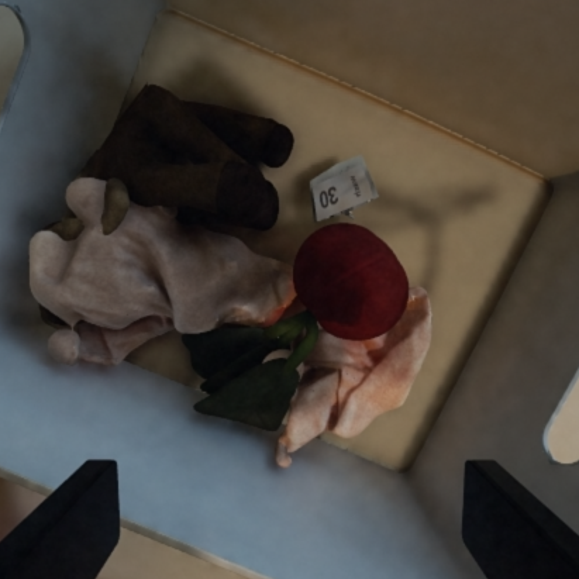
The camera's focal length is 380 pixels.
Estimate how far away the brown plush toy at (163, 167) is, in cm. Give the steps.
Real span: about 12.4 cm
Edges: (94, 152), (277, 192)
Apparent span = sqrt((277 - 94)^2 + (192 - 152)^2) = 187 px
Depth = focal length * real span / apparent span = 380 * 12.4 / 187 = 25.2 cm
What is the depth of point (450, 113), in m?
0.27
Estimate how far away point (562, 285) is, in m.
0.26
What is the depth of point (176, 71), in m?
0.30
